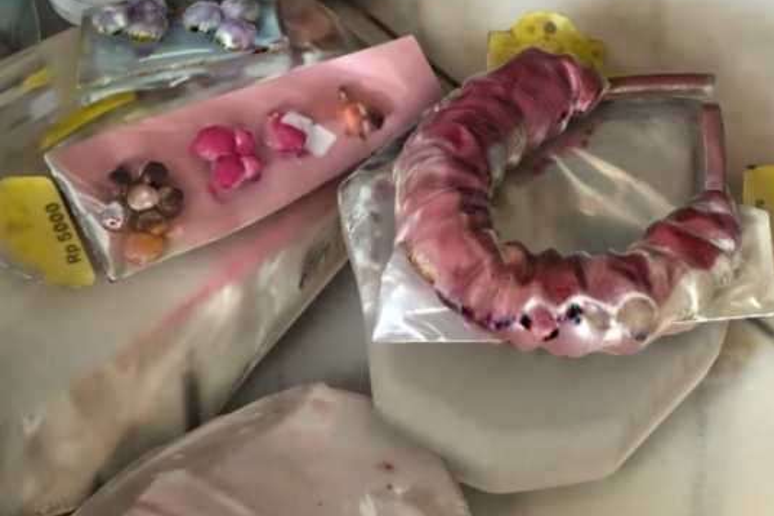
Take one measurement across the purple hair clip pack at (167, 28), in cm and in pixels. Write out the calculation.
Actual span ≈ 8.4 cm
Opposite edges: (78, 47), (281, 6)
Span in the image = √((281 - 78)² + (47 - 6)²) = 207 px
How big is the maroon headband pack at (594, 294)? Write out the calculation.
Actual span ≈ 15.0 cm
Opposite edges: (416, 120), (692, 389)
Span in the image = √((692 - 416)² + (389 - 120)²) = 385 px
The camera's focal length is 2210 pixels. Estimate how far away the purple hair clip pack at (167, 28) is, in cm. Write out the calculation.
Depth = focal length × actual span / span in the image = 2210 × 8.4 / 207 = 89.7 cm
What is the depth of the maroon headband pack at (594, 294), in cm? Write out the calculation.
Depth = focal length × actual span / span in the image = 2210 × 15.0 / 385 = 86.1 cm
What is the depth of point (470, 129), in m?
0.833
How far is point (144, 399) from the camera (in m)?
0.872
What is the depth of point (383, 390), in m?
0.822
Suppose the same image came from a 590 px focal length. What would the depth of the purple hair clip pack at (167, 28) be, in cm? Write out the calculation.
Depth = focal length × actual span / span in the image = 590 × 8.4 / 207 = 23.9 cm
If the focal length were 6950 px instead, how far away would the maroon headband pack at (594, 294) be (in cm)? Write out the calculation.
Depth = focal length × actual span / span in the image = 6950 × 15.0 / 385 = 270.8 cm
